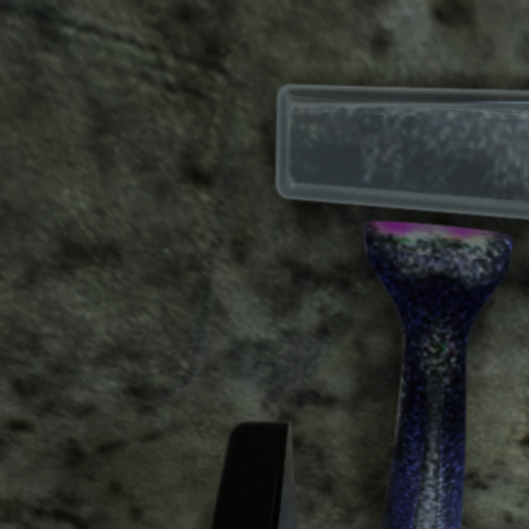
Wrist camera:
fingertip plane to the surface at x=373, y=527 ... 3.6cm
lateral correction for the surface at x=20, y=373 ... left: 6.6cm
fingers to the surface at x=115, y=235 forward along the gripper's pointing direction ... 3.4cm
the surface at x=115, y=235 left or right of hand ... left
the surface at x=20, y=373 along-axis offset from the fingertips ... 3.5cm
lateral correction for the surface at x=373, y=527 ... left: 0.8cm
